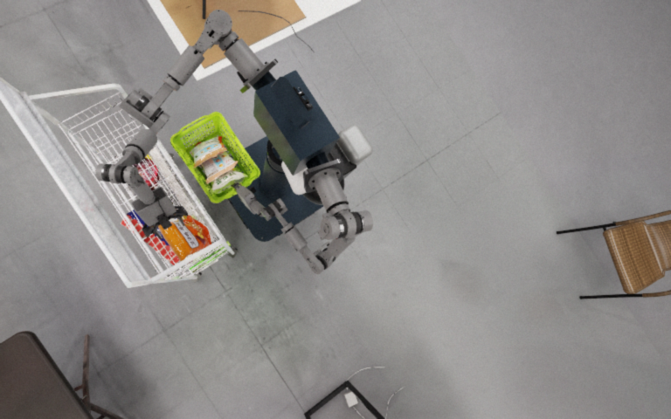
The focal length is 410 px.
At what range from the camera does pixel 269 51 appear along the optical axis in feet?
9.110

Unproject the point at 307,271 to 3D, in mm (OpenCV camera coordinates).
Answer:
(-173, 388, 2609)

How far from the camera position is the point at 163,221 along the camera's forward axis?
49.57 inches

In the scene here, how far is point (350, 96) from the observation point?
9.359 feet

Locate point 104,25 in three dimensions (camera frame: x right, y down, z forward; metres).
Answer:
(-1.435, -1.142, 2.571)

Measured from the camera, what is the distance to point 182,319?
2.411 m

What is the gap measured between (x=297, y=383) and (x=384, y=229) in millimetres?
1107

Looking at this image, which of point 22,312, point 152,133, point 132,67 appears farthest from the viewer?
point 132,67

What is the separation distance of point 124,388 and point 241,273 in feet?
2.884

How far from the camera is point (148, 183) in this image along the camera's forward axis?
6.532 feet

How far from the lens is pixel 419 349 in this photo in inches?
105.72

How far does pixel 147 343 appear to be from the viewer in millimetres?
2353

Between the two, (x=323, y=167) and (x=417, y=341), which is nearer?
(x=323, y=167)

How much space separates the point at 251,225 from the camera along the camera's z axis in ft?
7.660

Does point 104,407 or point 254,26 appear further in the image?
point 254,26

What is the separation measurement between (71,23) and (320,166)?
218.1 cm

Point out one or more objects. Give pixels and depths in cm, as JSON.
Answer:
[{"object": "green basket", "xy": [215, 117], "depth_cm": 188.2}, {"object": "snack rack", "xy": [100, 217], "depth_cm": 121.7}]

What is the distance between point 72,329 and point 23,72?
4.993 ft
